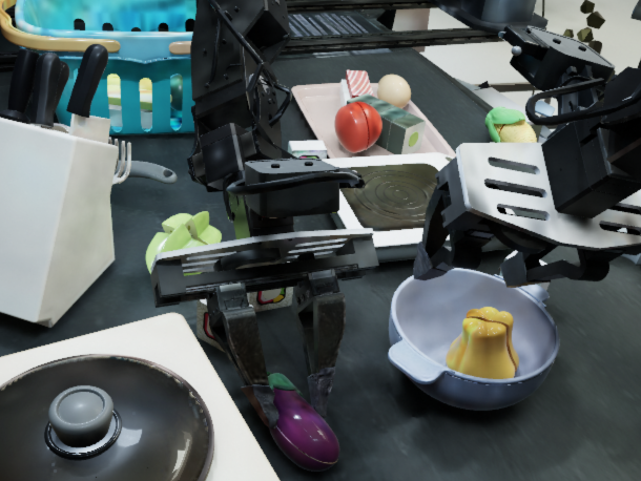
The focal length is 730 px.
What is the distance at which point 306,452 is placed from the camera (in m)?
0.45

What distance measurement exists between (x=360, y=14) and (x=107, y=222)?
0.79 metres

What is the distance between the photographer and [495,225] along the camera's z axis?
15.79 inches

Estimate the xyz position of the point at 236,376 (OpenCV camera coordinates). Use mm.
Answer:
(-61, 99, 530)

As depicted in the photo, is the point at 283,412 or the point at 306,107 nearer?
the point at 283,412

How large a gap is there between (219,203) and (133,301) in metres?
0.17

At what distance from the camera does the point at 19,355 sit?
1.241ft

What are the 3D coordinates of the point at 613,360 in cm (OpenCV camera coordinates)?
(23.7, 9.7, 58.4)

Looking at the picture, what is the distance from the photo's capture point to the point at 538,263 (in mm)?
514

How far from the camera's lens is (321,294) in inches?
18.89

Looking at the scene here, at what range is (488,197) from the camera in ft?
1.30

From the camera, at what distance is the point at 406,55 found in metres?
1.10

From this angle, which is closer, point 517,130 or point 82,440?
point 82,440

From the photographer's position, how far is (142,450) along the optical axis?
31.9 cm

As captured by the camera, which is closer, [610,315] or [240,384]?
[240,384]

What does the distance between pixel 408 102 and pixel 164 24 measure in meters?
0.35

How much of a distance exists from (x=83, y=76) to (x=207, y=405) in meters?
0.28

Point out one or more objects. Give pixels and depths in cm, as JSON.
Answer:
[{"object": "purple eggplant", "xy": [311, 440], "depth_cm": 45.1}, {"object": "toy knife", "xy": [88, 64], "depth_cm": 51.7}, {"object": "red tomato", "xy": [374, 128], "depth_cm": 79.7}]
